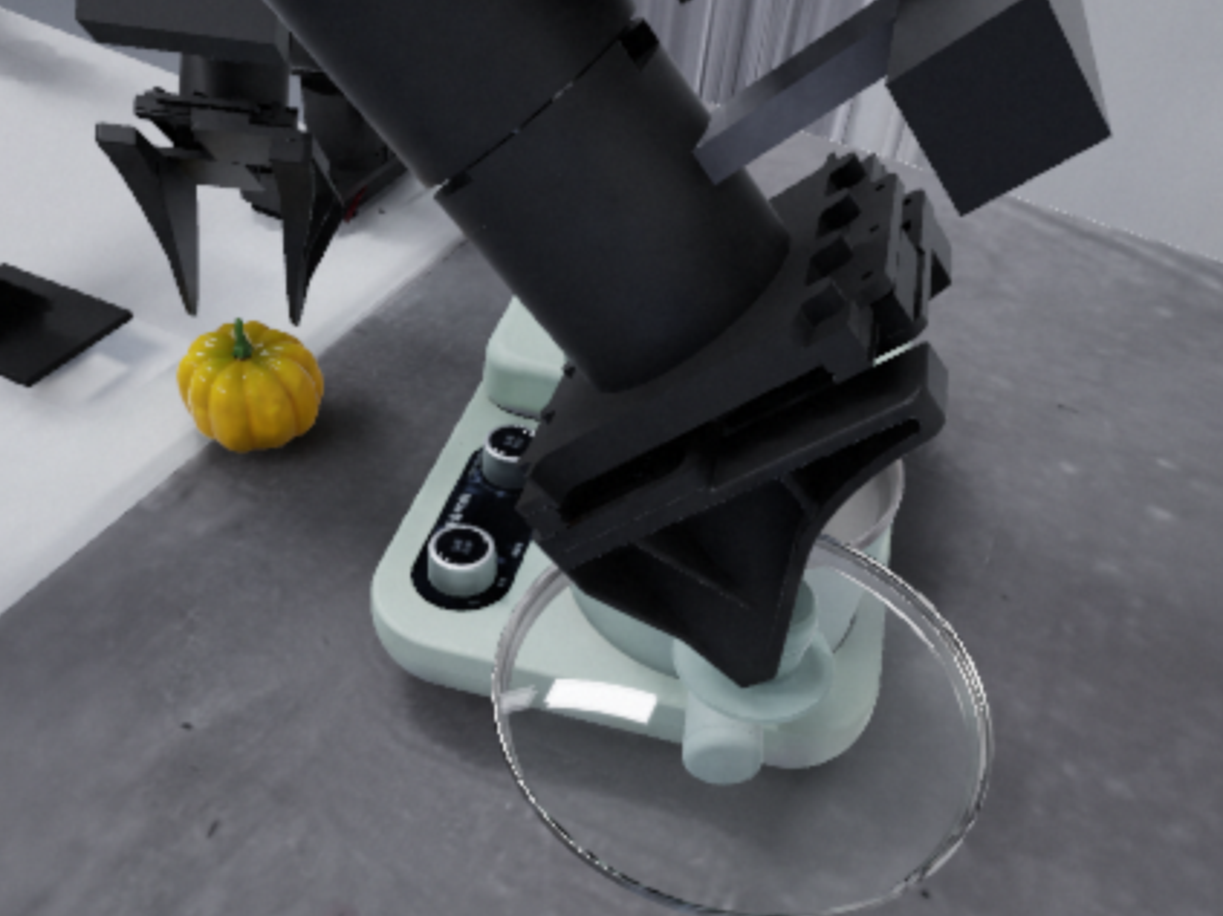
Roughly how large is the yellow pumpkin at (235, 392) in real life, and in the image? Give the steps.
Physical size ≈ 7.9 cm
Endpoints: (190, 416), (311, 355)
Size in the image = √((311 - 190)² + (416 - 355)²) = 136 px
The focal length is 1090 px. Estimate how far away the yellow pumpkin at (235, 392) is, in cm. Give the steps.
Depth = focal length · physical size / size in the image = 1090 · 7.9 / 136 = 63.3 cm
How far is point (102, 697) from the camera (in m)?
0.536
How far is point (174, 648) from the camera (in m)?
0.563
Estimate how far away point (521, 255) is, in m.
0.219
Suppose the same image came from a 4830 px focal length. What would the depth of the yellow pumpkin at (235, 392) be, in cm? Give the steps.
Depth = focal length · physical size / size in the image = 4830 · 7.9 / 136 = 280.6 cm
